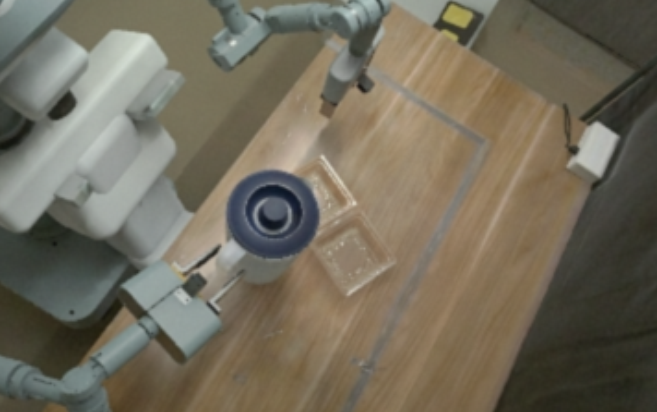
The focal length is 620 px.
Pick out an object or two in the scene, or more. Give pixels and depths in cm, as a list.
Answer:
- white power outlet box (591, 154): 149.3 cm
- pitcher (229, 263): 102.8 cm

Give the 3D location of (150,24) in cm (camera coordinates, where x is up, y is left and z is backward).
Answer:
(72.2, 71.1, -240.9)

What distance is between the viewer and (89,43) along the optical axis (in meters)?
2.33

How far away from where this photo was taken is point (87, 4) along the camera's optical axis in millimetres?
2383

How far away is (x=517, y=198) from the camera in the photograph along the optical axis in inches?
57.73

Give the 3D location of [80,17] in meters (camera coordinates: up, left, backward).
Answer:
(0.738, 0.974, -2.358)

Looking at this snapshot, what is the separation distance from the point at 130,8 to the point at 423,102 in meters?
1.48

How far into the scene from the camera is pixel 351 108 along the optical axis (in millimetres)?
1458

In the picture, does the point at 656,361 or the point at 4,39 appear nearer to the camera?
the point at 4,39

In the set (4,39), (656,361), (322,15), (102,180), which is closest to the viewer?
(4,39)

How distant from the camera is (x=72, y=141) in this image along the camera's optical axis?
128.9 centimetres

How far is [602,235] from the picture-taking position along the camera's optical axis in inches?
50.84

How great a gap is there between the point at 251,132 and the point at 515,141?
1.12m

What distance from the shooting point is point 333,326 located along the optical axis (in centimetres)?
127.9

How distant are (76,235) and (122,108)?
1.765 feet

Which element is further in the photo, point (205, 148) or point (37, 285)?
point (205, 148)

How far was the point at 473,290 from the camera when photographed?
53.80 inches

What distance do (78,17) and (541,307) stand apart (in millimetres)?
1992
